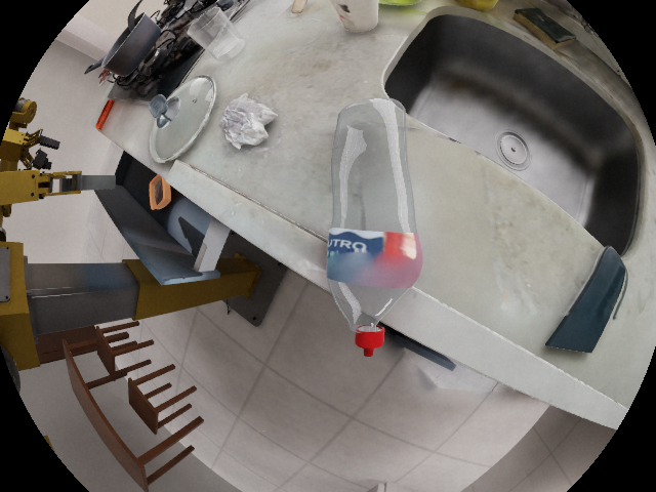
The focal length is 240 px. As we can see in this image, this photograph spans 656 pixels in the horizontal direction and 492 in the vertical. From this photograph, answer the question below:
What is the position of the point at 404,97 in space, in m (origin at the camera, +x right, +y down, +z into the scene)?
(0.129, -0.250, 0.331)

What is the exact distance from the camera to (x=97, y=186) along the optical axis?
0.226 metres

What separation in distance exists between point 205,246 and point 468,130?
1.954 feet

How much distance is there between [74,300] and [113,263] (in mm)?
219

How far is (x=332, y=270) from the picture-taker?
188 mm

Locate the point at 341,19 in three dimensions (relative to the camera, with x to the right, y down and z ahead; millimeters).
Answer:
(19, -308, 217)

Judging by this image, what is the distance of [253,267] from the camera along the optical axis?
1.242 m

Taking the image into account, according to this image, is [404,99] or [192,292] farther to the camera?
[192,292]

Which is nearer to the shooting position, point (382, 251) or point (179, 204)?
point (382, 251)

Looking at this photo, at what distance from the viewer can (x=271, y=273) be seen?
1.226 meters

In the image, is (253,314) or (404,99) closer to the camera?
(404,99)

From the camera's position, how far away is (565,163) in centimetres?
28.0

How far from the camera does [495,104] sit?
0.322m

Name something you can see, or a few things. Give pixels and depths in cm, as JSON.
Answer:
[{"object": "clear bottle", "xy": [364, 197], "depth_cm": 17.9}, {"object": "grey bean pot", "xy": [130, 66], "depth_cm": 27.9}, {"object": "clear cup", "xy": [216, 26], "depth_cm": 21.5}, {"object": "orange plastic tub", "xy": [161, 194], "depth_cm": 60.0}, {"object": "glass pan lid", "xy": [175, 118], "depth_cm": 27.9}]

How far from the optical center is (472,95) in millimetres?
336

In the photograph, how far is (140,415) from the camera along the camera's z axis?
1.023 metres

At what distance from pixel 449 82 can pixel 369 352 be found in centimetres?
49.0

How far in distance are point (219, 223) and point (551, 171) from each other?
71.6 cm
